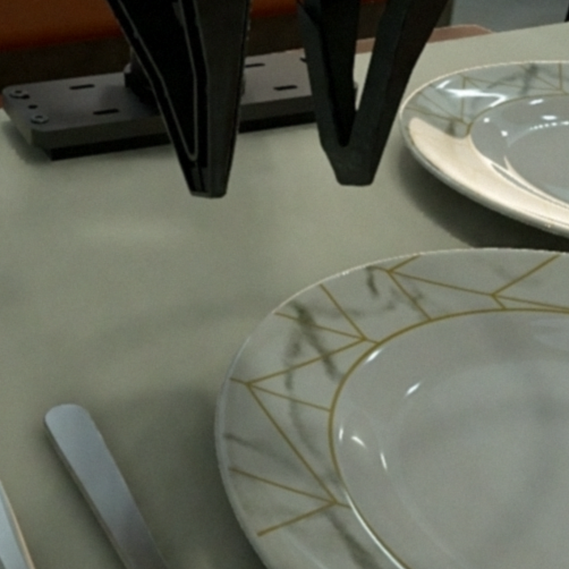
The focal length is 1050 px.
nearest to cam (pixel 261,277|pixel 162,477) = pixel 162,477
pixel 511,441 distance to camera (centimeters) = 36.8
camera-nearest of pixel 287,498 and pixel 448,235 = pixel 287,498
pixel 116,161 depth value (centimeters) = 55.2
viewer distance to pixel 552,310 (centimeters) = 42.7
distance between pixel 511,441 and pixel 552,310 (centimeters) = 7.9
